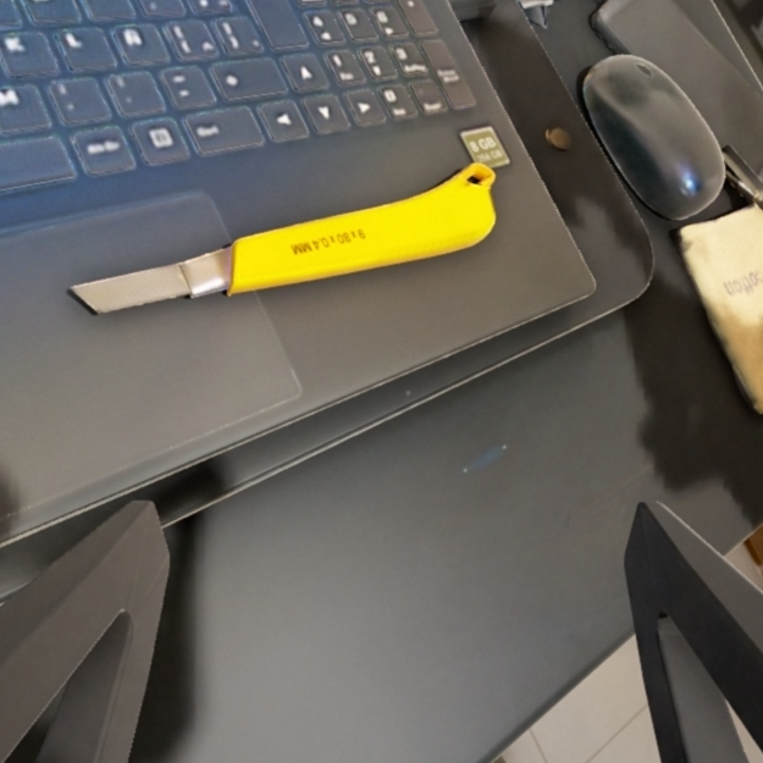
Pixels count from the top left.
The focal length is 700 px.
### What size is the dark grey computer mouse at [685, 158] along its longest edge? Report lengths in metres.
0.098 m

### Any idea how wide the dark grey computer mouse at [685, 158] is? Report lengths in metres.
0.053 m

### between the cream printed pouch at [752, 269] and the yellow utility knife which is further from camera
The cream printed pouch

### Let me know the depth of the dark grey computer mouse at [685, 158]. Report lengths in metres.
0.366 m

